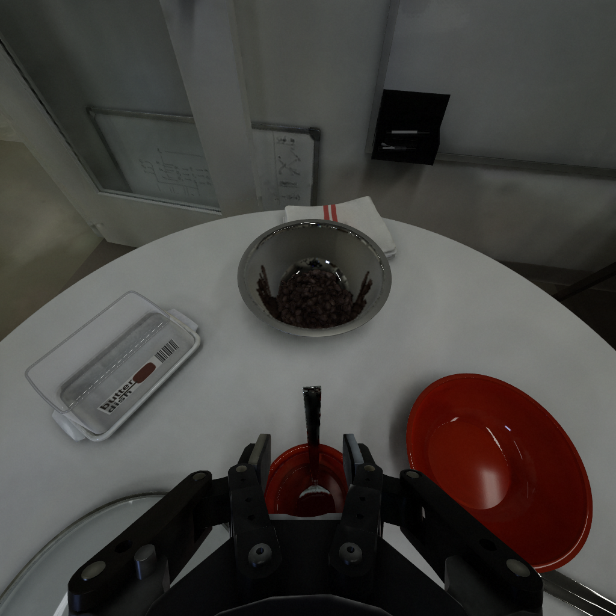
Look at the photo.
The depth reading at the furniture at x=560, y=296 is 121.8 centimeters.
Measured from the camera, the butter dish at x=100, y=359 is 29.4 centimeters away.
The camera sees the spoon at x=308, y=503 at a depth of 27.3 centimeters.
